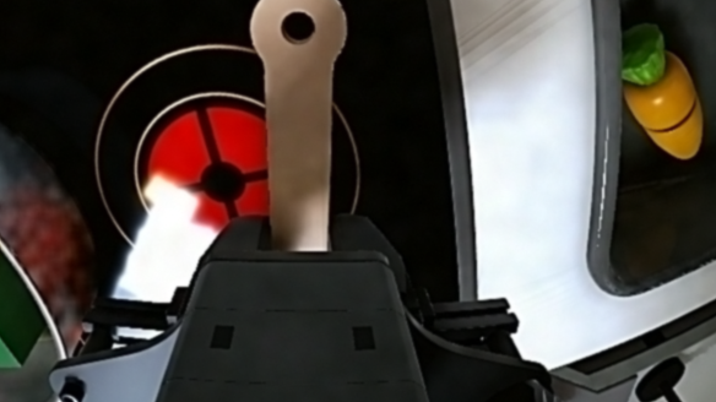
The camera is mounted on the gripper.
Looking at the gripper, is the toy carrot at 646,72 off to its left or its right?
right
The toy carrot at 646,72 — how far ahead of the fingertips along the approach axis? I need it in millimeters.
50mm
